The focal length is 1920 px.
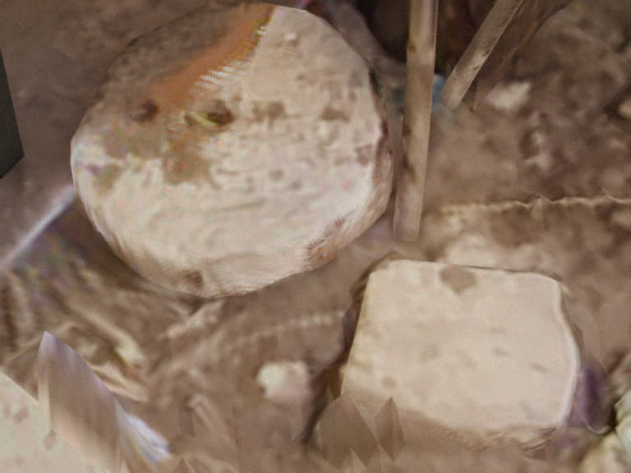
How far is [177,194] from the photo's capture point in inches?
69.30

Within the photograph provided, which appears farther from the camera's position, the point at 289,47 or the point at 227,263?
the point at 289,47

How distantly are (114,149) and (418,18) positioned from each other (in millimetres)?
308

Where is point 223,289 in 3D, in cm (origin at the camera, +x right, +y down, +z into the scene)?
(-8.4, 4.9, 175.6)

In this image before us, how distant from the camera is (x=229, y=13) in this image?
1880mm

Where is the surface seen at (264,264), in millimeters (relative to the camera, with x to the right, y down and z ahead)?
(-46, 26, 1742)

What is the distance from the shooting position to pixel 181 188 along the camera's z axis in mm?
1764

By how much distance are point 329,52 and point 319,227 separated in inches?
7.97

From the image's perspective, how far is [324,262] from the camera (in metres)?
1.785

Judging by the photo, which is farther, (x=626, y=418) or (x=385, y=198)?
(x=385, y=198)

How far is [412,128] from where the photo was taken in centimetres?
179.9

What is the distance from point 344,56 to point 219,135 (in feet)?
0.498

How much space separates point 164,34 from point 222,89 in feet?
0.290

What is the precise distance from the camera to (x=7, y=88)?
176.1cm

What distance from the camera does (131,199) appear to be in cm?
175.7

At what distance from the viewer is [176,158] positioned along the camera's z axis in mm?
1783
